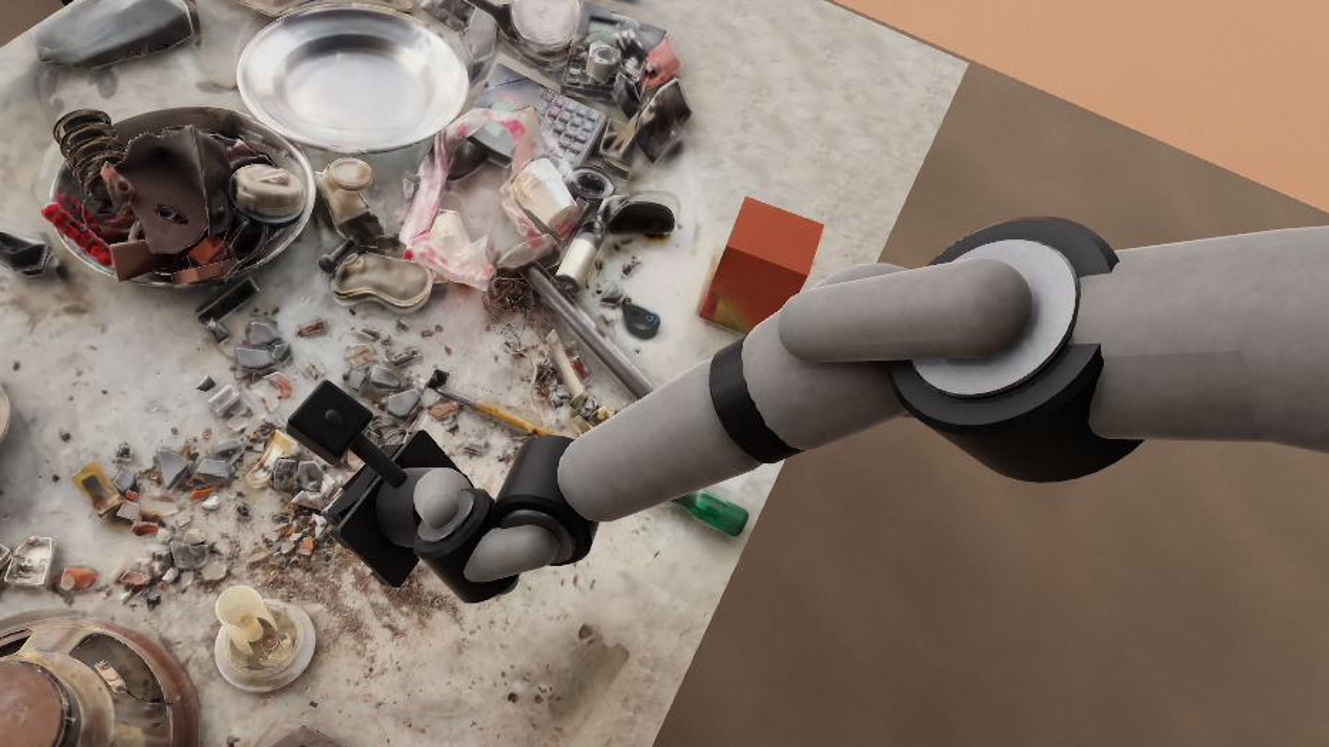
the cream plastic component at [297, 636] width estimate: 7.3 cm
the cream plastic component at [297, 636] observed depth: 66.1 cm
